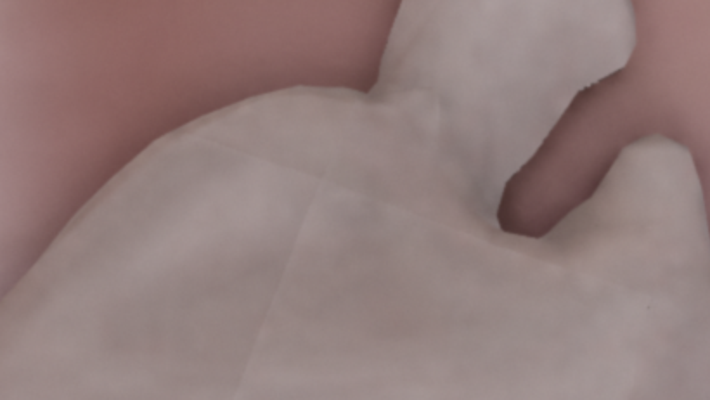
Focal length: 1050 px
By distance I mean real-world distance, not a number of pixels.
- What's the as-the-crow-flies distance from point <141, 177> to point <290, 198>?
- 18 millimeters
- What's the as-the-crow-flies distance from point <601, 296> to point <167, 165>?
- 52 millimeters
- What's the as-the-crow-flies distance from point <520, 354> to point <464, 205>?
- 24 millimeters
